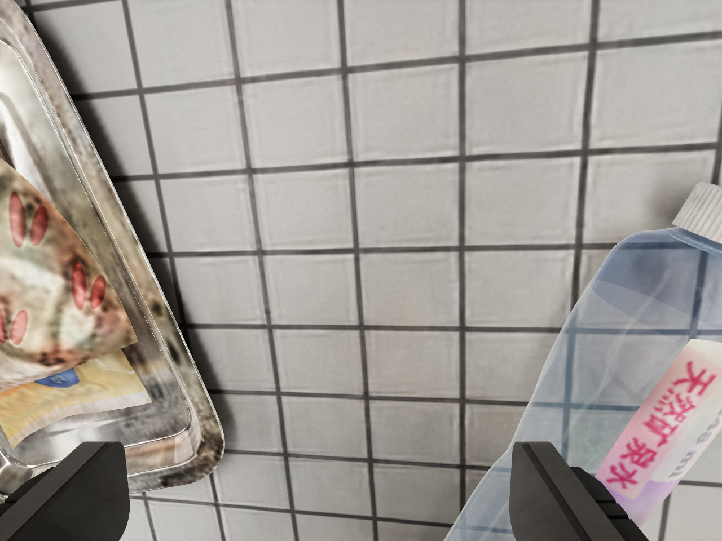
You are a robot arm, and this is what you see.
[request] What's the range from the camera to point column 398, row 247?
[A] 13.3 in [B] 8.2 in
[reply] B
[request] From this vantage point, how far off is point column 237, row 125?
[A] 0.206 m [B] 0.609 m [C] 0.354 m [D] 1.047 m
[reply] A
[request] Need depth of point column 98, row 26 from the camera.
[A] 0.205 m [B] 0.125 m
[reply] A
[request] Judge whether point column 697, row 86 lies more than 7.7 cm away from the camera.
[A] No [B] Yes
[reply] B
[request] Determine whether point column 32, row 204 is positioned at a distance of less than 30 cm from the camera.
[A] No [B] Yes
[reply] B
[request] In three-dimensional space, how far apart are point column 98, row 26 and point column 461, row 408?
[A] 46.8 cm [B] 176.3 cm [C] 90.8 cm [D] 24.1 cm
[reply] D
